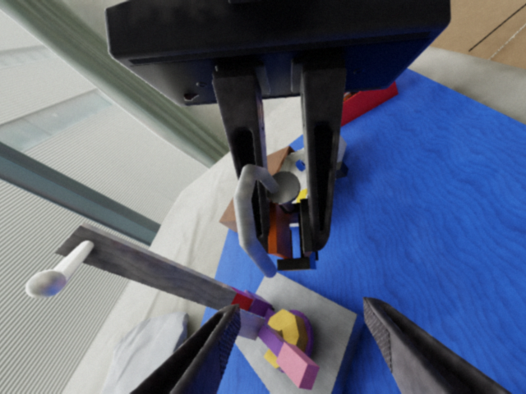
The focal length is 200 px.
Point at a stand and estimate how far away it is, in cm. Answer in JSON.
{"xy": [311, 376], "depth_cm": 13.5}
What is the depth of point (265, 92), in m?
0.104
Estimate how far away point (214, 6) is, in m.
0.070
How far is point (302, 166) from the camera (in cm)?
40.2
